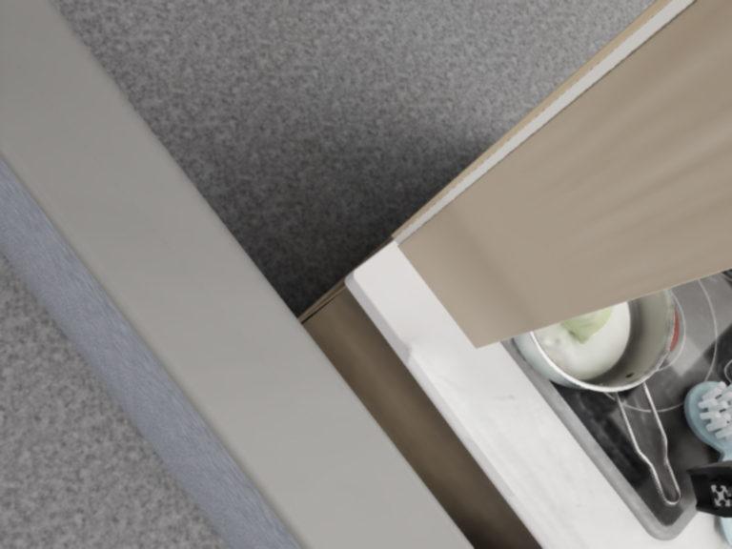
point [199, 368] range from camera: 233 millimetres
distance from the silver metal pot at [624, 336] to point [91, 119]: 331 millimetres
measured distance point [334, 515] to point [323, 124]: 958 millimetres
